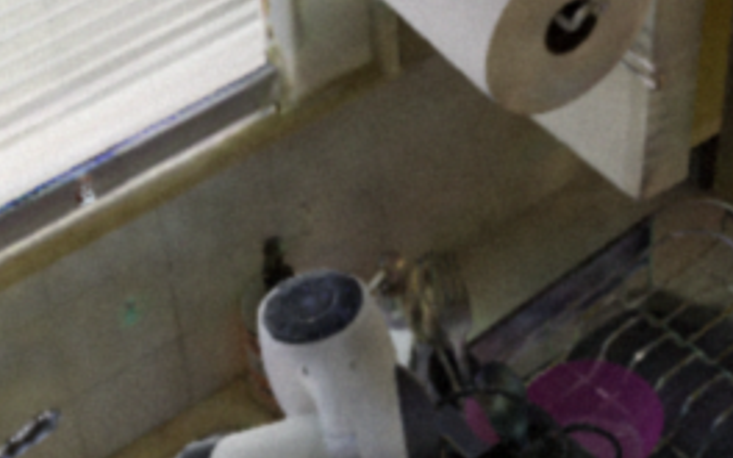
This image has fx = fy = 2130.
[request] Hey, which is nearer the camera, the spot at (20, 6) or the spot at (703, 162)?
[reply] spot at (20, 6)
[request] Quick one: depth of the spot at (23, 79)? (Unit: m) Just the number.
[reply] 1.54
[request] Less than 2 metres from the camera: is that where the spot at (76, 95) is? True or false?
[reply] true
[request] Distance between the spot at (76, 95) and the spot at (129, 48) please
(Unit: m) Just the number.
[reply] 0.05
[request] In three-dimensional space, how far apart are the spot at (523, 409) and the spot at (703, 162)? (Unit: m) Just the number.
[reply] 0.45
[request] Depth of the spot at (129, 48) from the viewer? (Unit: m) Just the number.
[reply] 1.59
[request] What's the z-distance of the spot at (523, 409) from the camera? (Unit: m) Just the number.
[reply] 1.65
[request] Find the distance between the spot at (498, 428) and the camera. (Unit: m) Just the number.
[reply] 1.65
